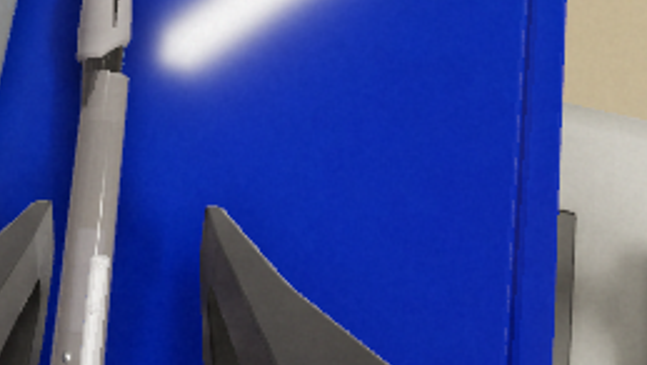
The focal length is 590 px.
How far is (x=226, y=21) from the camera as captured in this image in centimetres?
13.8

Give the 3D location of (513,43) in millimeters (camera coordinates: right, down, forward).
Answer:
(44, -35, 159)

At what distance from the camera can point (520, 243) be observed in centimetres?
15.3

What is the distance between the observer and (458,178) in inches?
5.93

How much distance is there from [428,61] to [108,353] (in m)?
0.100

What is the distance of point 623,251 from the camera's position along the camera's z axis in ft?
2.514

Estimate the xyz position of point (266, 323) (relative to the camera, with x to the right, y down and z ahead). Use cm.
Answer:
(-0.8, 1.6, 7.4)

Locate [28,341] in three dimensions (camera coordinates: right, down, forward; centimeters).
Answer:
(-4.9, 2.7, 9.3)

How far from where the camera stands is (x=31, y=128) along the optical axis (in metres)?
0.121

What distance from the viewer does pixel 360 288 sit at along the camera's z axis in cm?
14.0

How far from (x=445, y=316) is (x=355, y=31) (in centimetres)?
6.7

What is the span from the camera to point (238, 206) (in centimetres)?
13.4

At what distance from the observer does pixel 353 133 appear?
5.67 inches

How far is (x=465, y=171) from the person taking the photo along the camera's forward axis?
0.151 m
